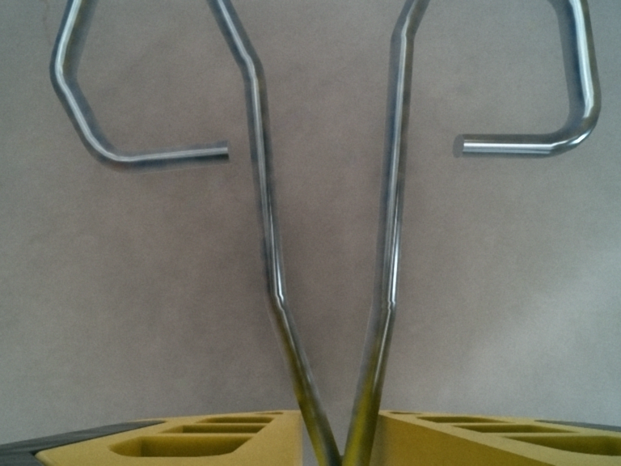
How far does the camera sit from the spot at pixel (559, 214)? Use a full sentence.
The range from the camera to the spot at pixel (559, 214) is 11.4 cm.
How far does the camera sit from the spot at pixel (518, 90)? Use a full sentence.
The range from the camera to the spot at pixel (518, 90) is 11.9 cm.
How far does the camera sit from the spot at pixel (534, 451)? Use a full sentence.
The range from the camera to the spot at pixel (534, 451) is 2.4 cm.
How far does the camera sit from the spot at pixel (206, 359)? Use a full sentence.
The range from the camera to the spot at pixel (206, 359) is 11.5 cm.
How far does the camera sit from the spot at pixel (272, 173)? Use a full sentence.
The range from the camera to the spot at pixel (272, 173) is 6.0 cm.
